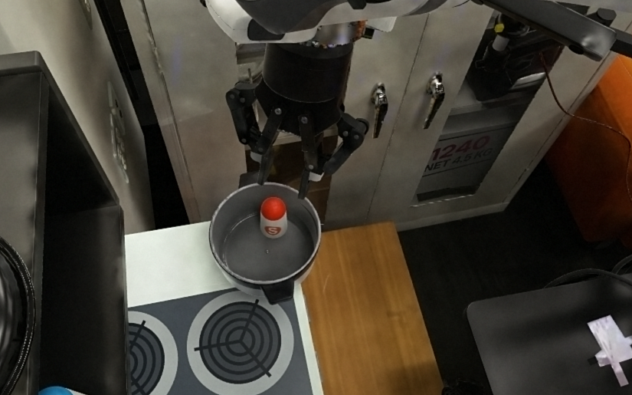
Question: What distance separates the grey pot near (294, 254) from the camera (inches)?
Answer: 26.5 inches

Question: Report the depth value at the spot at pixel (496, 235). [inches]
Answer: 65.0 inches

Question: The spot at pixel (305, 349) is how far from the camera (inches)?
Answer: 24.5 inches

Question: depth of the spot at pixel (603, 345)
[inches]
Answer: 30.0 inches

Question: What margin of depth does the spot at pixel (433, 241) have over the spot at pixel (84, 82) (inches)?
Answer: 24.8 inches

